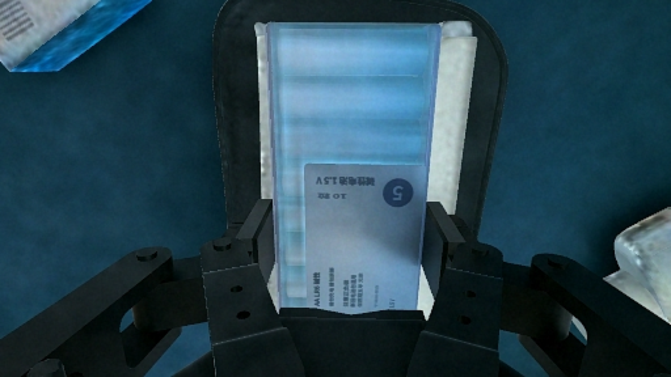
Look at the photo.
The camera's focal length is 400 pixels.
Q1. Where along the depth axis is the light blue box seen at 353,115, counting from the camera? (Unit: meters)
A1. 0.127 m, roughly.

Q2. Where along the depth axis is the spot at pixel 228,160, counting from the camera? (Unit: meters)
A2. 0.179 m, roughly.

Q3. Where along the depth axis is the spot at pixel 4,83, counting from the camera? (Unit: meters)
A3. 0.207 m, roughly.

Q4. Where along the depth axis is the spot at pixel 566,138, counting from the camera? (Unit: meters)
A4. 0.210 m, roughly.

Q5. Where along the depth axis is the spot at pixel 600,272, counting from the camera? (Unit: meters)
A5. 0.235 m, roughly.

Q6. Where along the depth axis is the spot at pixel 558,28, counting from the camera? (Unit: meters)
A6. 0.193 m, roughly.

